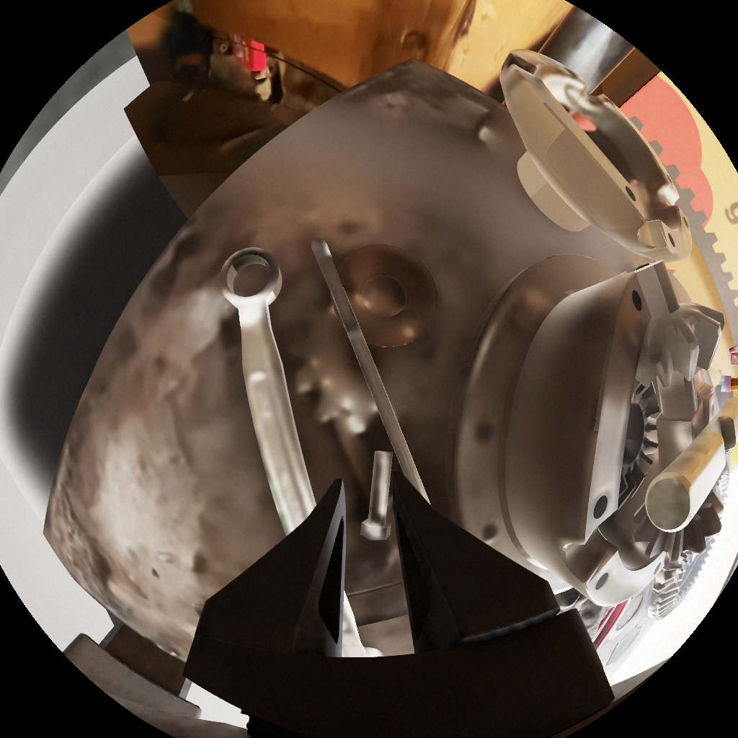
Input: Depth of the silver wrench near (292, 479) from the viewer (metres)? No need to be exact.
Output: 0.11
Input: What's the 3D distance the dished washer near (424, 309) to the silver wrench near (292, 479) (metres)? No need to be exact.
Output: 0.09
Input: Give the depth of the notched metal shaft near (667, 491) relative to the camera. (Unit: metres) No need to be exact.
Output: 0.05
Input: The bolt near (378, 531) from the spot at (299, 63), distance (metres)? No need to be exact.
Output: 0.56
